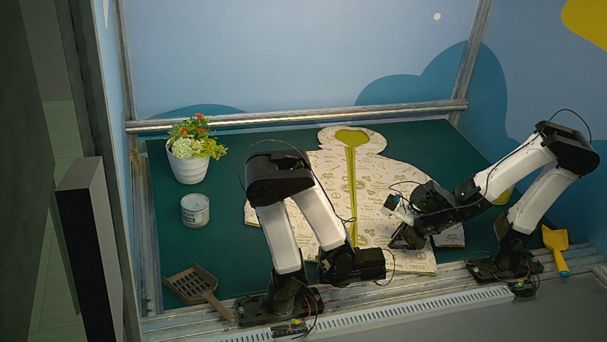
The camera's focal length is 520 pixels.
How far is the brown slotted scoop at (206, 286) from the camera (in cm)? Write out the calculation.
Actual span ≈ 7.9 cm
Edges: (194, 304), (214, 277)
Span in pixels = √((214 − 194)² + (304 − 277)²) = 34 px
Depth = focal length × actual span / span in pixels = 520 × 7.9 / 34 = 120.8 cm
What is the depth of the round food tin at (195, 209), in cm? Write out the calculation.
Actual span ≈ 9.7 cm
Edges: (195, 193), (195, 228)
Span in pixels = 228 − 193 = 35 px
Depth = focal length × actual span / span in pixels = 520 × 9.7 / 35 = 144.1 cm
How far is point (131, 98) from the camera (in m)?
1.607
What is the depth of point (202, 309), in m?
1.180
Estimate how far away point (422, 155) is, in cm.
179.8
